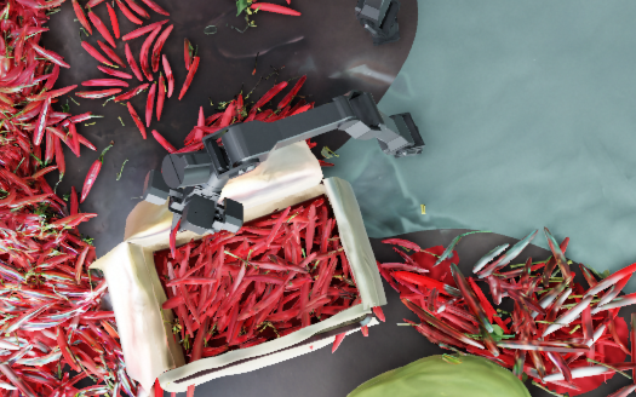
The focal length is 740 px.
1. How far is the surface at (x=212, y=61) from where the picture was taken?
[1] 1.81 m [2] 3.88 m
[1] 1.81 m
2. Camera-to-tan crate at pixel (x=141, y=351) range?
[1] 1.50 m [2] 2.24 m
[1] 1.50 m
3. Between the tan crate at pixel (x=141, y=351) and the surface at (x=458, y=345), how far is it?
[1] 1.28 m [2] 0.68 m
[2] 0.68 m
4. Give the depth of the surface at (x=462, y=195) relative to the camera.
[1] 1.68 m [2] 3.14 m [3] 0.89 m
[1] 1.68 m
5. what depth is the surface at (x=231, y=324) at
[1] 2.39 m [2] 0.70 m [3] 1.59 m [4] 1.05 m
[3] 1.59 m
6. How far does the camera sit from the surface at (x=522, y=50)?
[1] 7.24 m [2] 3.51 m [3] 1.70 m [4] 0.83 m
[3] 1.70 m
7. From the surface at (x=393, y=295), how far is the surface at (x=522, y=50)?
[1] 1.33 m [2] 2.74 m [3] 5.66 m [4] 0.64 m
[4] 0.64 m
